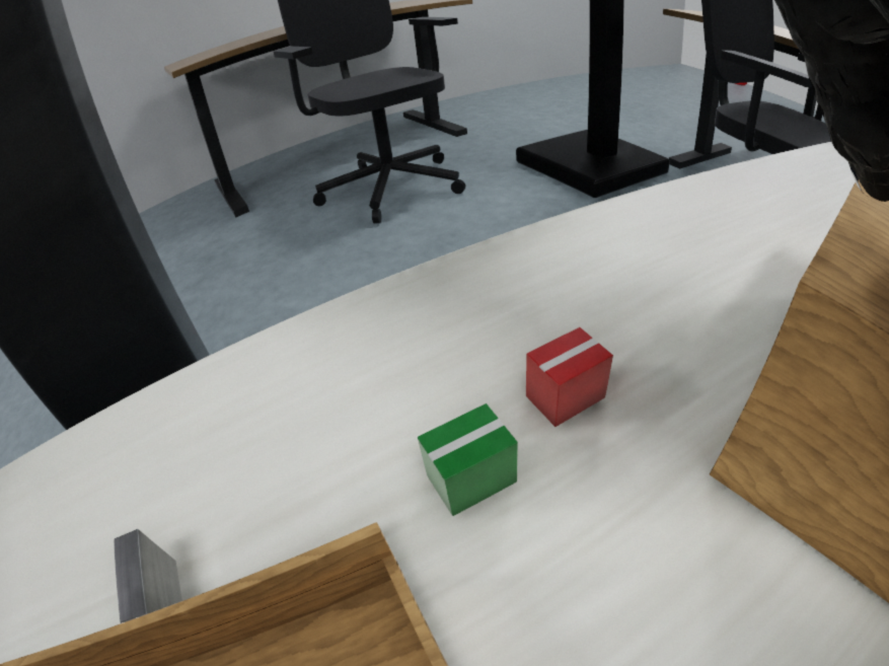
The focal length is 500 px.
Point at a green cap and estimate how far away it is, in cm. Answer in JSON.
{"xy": [460, 450], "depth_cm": 14.2}
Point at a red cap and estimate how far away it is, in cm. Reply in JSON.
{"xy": [575, 382], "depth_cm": 15.9}
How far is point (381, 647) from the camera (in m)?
0.118
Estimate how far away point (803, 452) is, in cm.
11.5
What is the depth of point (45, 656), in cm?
8.6
